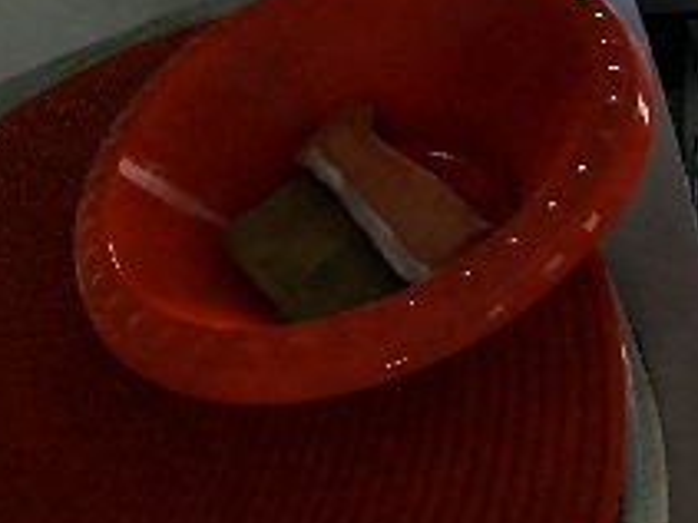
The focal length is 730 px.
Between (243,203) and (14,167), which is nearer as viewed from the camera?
(243,203)

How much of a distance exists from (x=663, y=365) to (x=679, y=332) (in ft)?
0.04

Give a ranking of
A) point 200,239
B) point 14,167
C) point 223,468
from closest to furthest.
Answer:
point 223,468
point 200,239
point 14,167

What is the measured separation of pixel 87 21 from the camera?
682 millimetres

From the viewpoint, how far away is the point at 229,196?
0.22 m

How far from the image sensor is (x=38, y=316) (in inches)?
9.68

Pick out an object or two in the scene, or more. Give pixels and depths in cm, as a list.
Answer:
- whitish woven place mat [653,484]: 14.9 cm
- red round bowl [537,163]: 18.4 cm

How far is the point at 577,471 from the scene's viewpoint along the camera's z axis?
14.5 cm

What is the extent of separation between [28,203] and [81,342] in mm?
96

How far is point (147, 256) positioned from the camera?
0.18 metres

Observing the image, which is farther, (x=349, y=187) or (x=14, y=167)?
(x=14, y=167)

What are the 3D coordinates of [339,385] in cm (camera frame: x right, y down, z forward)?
(-0.2, 2.2, 13.2)

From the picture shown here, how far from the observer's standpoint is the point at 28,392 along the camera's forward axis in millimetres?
225

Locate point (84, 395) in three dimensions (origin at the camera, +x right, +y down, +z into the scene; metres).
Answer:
(-0.083, 0.038, 0.214)

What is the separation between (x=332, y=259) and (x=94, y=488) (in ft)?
0.30

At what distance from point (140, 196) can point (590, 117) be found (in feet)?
0.39

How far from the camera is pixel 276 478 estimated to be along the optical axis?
173mm

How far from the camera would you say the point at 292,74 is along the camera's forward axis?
0.740 feet
